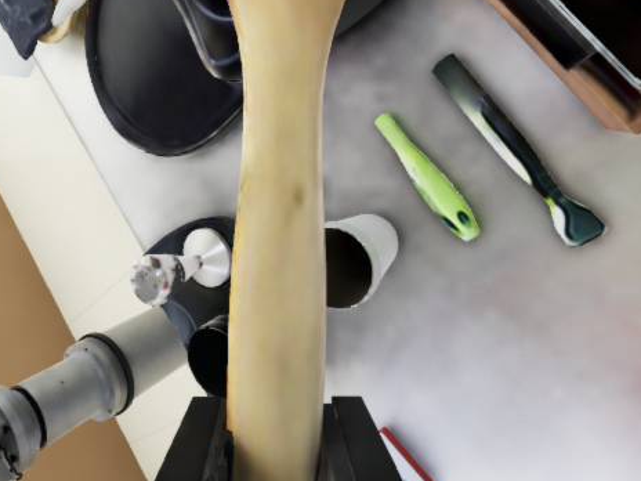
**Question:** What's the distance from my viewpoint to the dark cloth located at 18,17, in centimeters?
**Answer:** 43 cm.

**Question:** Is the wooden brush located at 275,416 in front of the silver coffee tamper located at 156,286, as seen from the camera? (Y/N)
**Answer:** Y

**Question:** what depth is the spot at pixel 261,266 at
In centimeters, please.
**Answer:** About 7 cm from the camera.

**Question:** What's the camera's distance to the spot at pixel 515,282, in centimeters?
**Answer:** About 32 cm from the camera.

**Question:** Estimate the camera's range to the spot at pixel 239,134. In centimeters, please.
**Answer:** I'd estimate 38 cm.

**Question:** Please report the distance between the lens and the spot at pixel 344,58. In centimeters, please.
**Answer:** 33 cm or so.

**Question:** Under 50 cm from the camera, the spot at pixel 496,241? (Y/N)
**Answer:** Y

